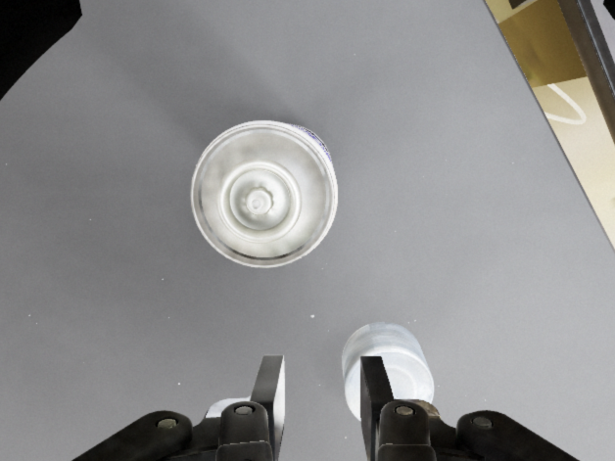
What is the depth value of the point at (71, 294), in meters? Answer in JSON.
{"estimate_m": 0.410}
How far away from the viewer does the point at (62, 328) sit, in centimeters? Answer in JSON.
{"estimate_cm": 41.4}
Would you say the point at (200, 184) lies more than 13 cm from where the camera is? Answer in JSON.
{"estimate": true}
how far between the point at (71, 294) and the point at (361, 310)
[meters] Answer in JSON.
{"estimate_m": 0.210}
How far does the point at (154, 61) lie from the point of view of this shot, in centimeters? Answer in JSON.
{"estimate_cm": 37.9}
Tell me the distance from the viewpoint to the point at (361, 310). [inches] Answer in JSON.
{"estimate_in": 16.0}
